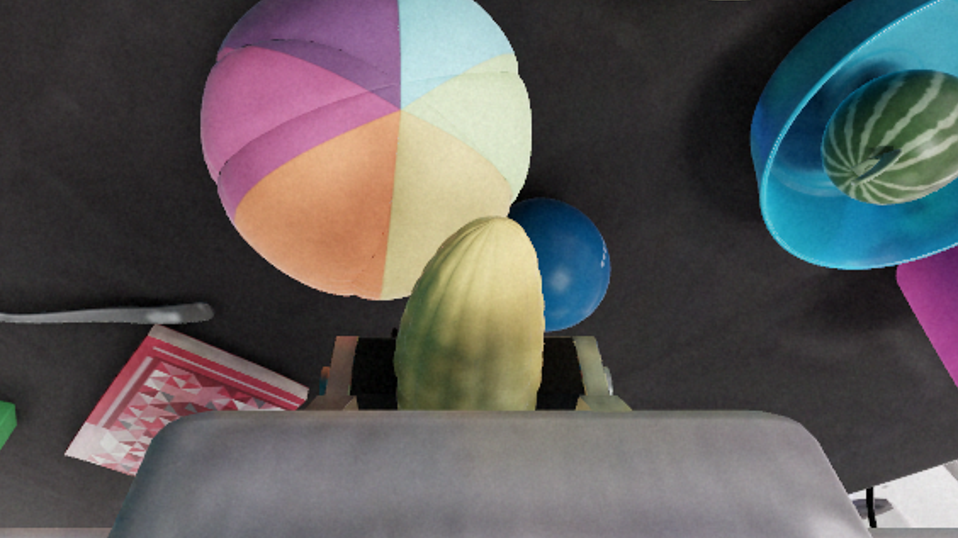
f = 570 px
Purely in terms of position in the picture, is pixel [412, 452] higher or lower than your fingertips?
lower

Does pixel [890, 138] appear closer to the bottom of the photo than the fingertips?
no

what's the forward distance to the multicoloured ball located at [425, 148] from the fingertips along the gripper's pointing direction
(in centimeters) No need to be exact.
~5cm

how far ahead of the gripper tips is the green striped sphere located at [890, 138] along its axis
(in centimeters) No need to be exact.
~10cm

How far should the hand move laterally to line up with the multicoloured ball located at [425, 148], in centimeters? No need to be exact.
1cm left

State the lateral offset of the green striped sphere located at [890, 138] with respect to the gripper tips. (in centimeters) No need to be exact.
16cm right

